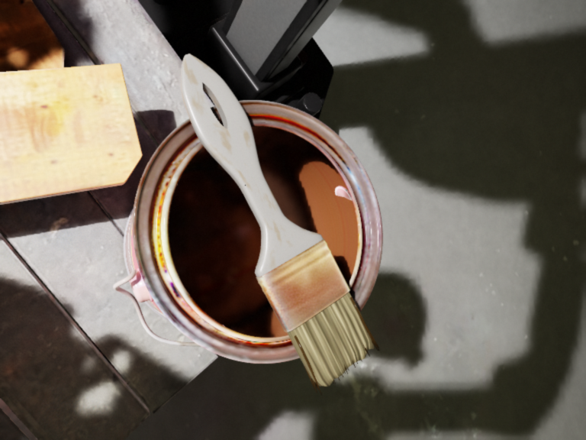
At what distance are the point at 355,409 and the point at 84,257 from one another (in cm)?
120.1

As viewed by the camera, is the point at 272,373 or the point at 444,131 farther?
the point at 444,131

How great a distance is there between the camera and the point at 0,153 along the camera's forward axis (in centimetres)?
32.9

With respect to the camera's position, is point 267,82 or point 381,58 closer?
point 267,82

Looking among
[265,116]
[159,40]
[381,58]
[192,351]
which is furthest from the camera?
[381,58]

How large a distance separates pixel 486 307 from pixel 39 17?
5.473 feet

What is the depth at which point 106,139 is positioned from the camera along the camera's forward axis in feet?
1.171

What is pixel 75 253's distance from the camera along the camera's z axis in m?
0.408

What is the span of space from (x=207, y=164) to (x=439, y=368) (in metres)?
1.378

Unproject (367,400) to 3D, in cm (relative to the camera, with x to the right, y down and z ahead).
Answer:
(24.2, 58.7, 140.7)

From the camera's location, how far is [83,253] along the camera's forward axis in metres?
0.410

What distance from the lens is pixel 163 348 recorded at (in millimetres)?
427

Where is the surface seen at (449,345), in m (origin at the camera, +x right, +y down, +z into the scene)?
(0.563, 0.453, 1.561)

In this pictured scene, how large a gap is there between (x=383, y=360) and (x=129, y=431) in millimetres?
1171

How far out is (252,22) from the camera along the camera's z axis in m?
0.850

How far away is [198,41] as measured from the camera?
1010mm

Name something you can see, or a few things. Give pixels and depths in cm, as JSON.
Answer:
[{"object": "grey handled paint brush", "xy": [291, 261], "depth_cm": 27.2}]

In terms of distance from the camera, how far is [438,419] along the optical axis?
1502 millimetres
